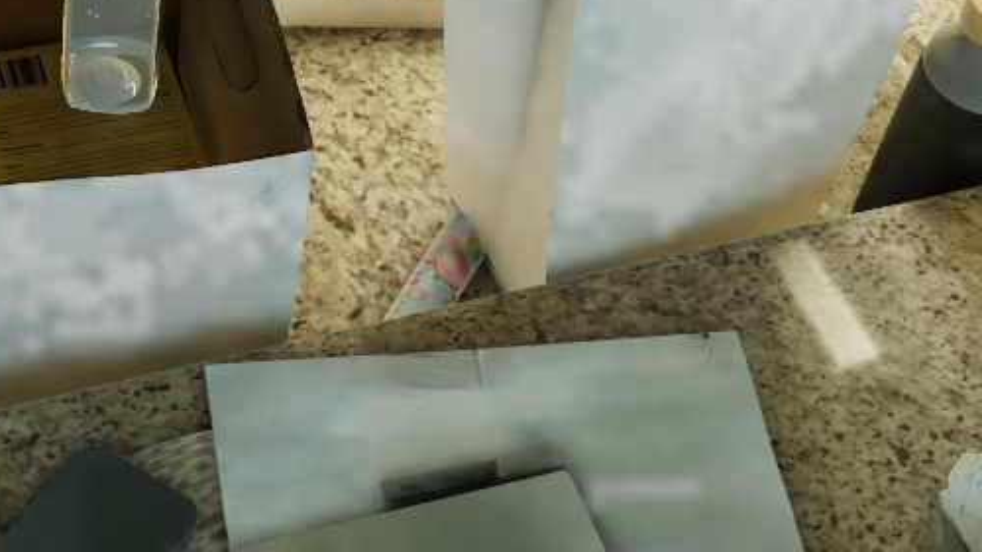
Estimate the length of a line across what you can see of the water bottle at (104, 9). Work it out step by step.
Real size ≈ 6.1 cm
Endpoints: (65, 7), (162, 13)
Size in pixels = √((162 - 65)² + (13 - 7)²) = 97 px
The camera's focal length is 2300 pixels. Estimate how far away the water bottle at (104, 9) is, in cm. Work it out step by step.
Distance from the camera = focal length · real size / size in pixels = 2300 · 6.1 / 97 = 144.6 cm
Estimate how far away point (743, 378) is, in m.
1.32
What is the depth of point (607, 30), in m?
1.25
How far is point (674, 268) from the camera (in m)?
1.38
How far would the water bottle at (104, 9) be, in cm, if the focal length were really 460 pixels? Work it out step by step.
Distance from the camera = focal length · real size / size in pixels = 460 · 6.1 / 97 = 28.9 cm
